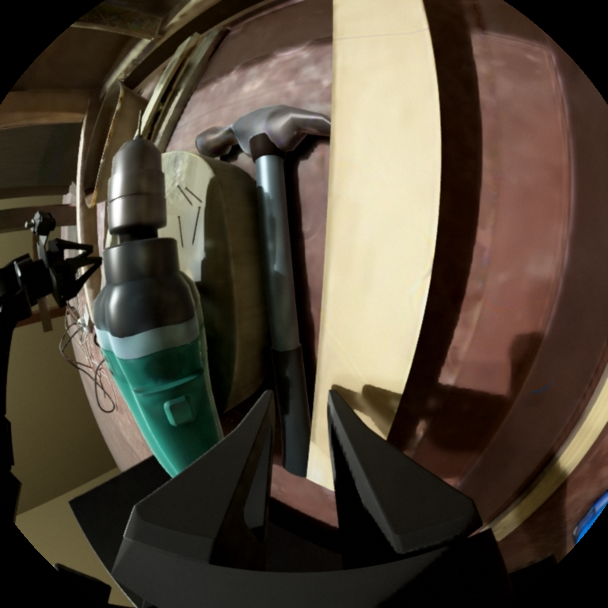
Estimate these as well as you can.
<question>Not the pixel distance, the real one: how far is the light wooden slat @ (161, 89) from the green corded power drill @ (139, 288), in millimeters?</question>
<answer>307 millimeters</answer>
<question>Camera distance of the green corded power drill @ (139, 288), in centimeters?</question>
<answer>10.7 centimeters</answer>
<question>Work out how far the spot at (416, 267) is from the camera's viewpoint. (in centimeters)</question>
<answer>9.3 centimeters</answer>
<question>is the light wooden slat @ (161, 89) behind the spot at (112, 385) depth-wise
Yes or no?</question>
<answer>No</answer>
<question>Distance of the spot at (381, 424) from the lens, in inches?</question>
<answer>4.8 inches</answer>
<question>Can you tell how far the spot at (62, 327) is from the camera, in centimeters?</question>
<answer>112.8 centimeters</answer>
